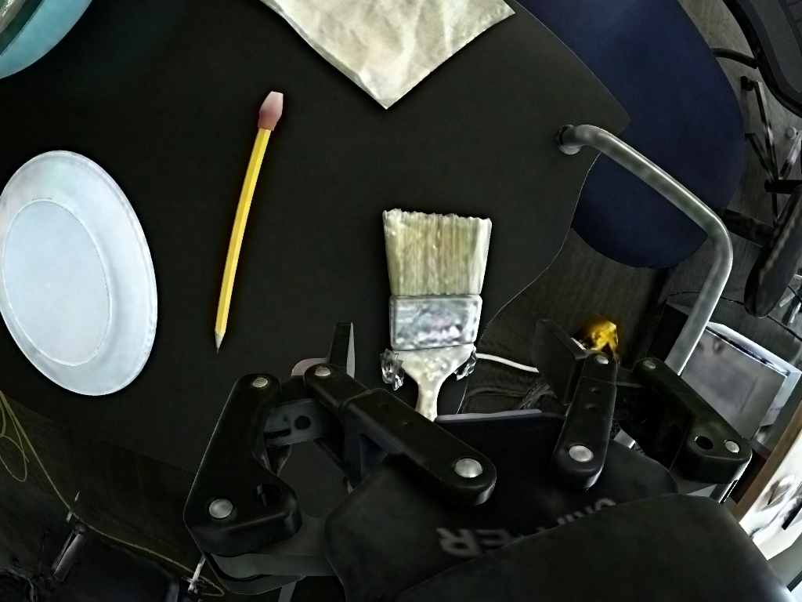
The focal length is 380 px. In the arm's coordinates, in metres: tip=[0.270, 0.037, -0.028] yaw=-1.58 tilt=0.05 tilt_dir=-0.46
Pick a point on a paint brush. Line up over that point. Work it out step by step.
Paint brush: pixel (435, 326)
Going straight down, the gripper lands at: (425, 294)
Error right in the picture: about 0.006 m
Error up in the picture: about -0.019 m
Picture right, in the arm's axes = (cos(yaw), sin(yaw)) = (cos(-1.58), sin(-1.58)) = (-0.009, -1.000)
Picture up, in the arm's axes = (-sin(yaw), cos(yaw)) = (1.000, -0.009)
Move = error right * picture right + error up * picture up = 0.006 * (-0.009, -1.000) + (-0.019) * (1.000, -0.009) = (-0.019, -0.006) m
Target = tip + move = (0.270, 0.037) + (-0.019, -0.006) = (0.251, 0.031) m
Length of the move = sqrt((-0.019)^2 + (-0.006)^2) = 0.01992 m
Lined up to begin with (within 0.02 m)? 0.01992 < 0.02, so yes
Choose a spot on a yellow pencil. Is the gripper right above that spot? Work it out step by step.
Yellow pencil: pixel (269, 117)
Going straight down, the gripper lands at: (425, 294)
Error right in the picture: about -0.086 m
Error up in the picture: about 0.100 m
Picture right, in the arm's axes = (cos(yaw), sin(yaw)) = (cos(-1.58), sin(-1.58)) = (-0.009, -1.000)
Picture up, in the arm's axes = (-sin(yaw), cos(yaw)) = (1.000, -0.009)
Move = error right * picture right + error up * picture up = -0.086 * (-0.009, -1.000) + 0.100 * (1.000, -0.009) = (0.101, 0.085) m
Target = tip + move = (0.270, 0.037) + (0.101, 0.085) = (0.371, 0.122) m
Length of the move = sqrt(0.101^2 + 0.085^2) = 0.132 m
Lined up (within 0.02 m)? 0.132 >= 0.02, so no
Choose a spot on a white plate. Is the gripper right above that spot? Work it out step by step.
White plate: pixel (97, 281)
Going straight down, the gripper lands at: (425, 294)
Error right in the picture: about -0.215 m
Error up in the picture: about 0.013 m
Picture right, in the arm's axes = (cos(yaw), sin(yaw)) = (cos(-1.58), sin(-1.58)) = (-0.009, -1.000)
Picture up, in the arm's axes = (-sin(yaw), cos(yaw)) = (1.000, -0.009)
Move = error right * picture right + error up * picture up = -0.215 * (-0.009, -1.000) + 0.013 * (1.000, -0.009) = (0.015, 0.215) m
Target = tip + move = (0.270, 0.037) + (0.015, 0.215) = (0.285, 0.252) m
Length of the move = sqrt(0.015^2 + 0.215^2) = 0.216 m
Lined up (within 0.02 m)? 0.216 >= 0.02, so no
